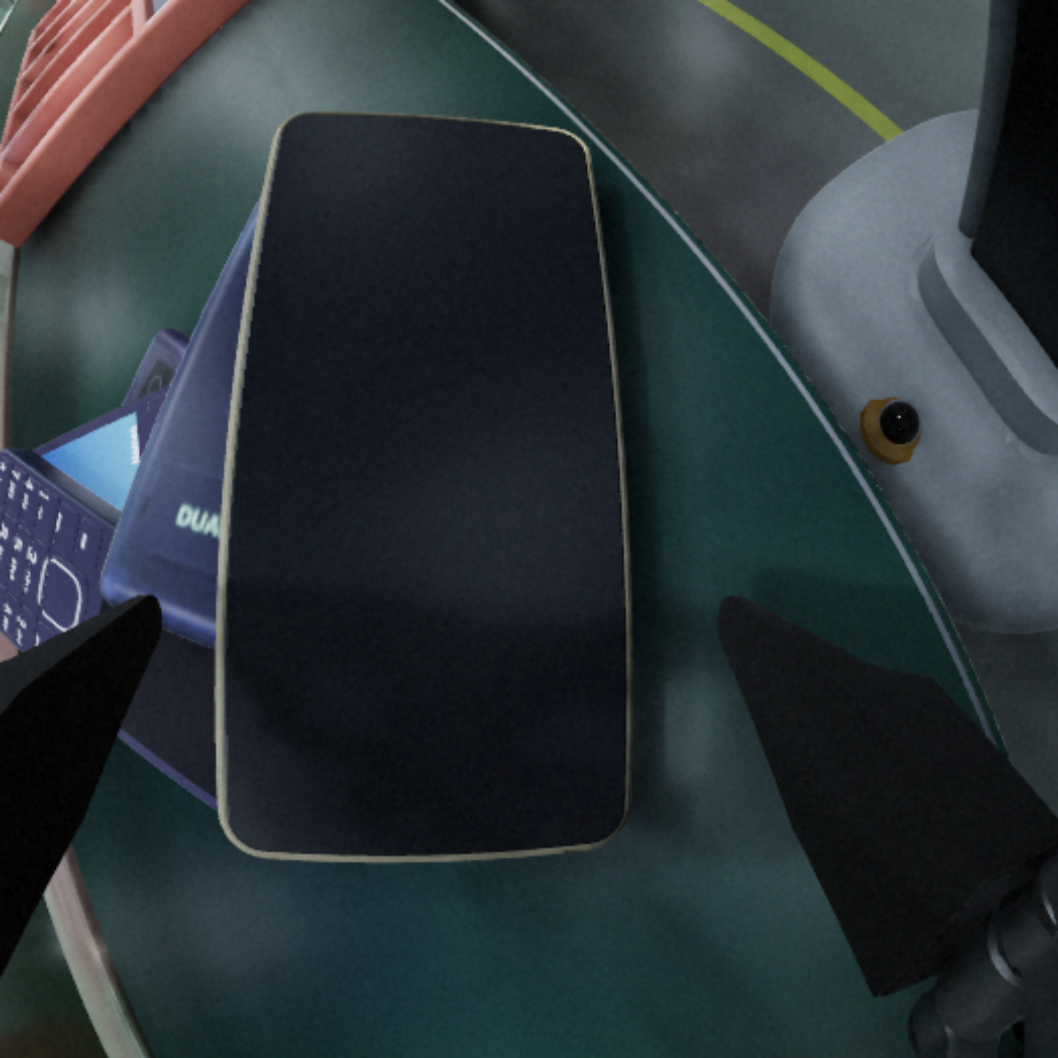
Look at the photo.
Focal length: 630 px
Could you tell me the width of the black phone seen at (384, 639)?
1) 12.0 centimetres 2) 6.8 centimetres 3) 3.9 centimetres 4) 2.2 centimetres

2)

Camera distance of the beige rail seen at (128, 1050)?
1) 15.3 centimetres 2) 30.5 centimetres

1)

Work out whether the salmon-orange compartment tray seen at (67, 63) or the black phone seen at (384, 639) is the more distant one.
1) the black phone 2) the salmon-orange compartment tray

2)

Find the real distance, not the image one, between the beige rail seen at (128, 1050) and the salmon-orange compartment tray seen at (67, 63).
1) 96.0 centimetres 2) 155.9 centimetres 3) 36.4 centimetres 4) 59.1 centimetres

4)

